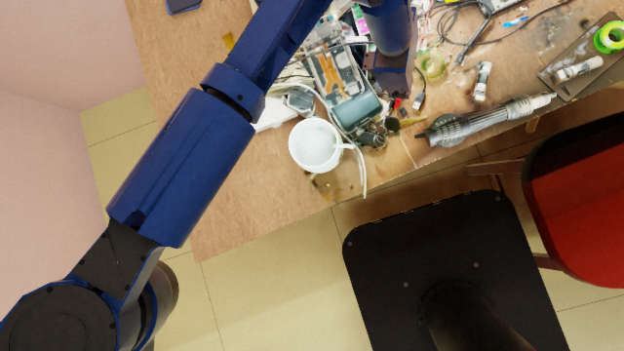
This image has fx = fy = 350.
Question: Compute the norm of the vector from the small white cylinder located at (564, 77) to the grey charger located at (298, 101).
Answer: Roughly 44.9 cm in a straight line.

Question: Depth estimate for pixel (595, 215), please.
Answer: It's 80.0 cm away.

Question: distance from pixel (595, 215) to the hot air gun located at (456, 124)?
Answer: The distance is about 48.0 cm.

Question: In this picture, how far from the camera is the grey charger located at (298, 101)?
Answer: About 65.2 cm.

Question: How far from the camera would you say pixel (131, 154) is?
Answer: Pixel (131, 154) sits about 157.4 cm away.

Question: Which sits in front relative to the camera, pixel (215, 337) or the mug located at (310, 151)?
Answer: the mug located at (310, 151)

